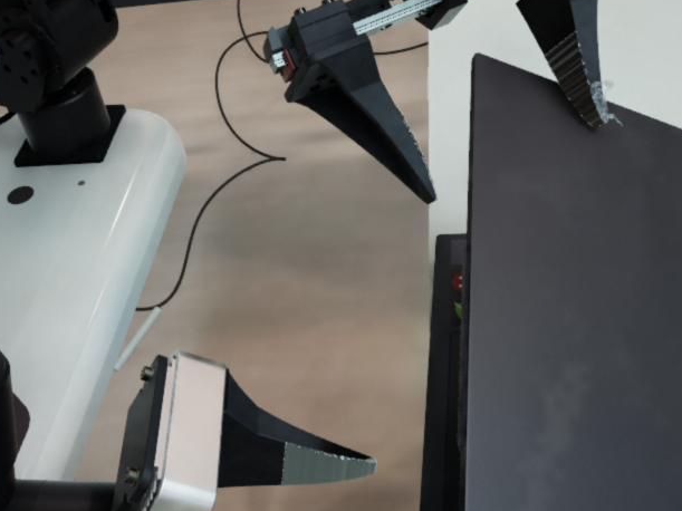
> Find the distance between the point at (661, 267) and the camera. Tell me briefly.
0.40 m from the camera.
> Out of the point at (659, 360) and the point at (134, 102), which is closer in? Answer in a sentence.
I'd say the point at (659, 360).
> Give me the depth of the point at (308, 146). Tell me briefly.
About 1.89 m from the camera.
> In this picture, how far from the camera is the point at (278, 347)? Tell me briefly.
1.52 m, roughly.
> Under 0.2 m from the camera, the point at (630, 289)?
No
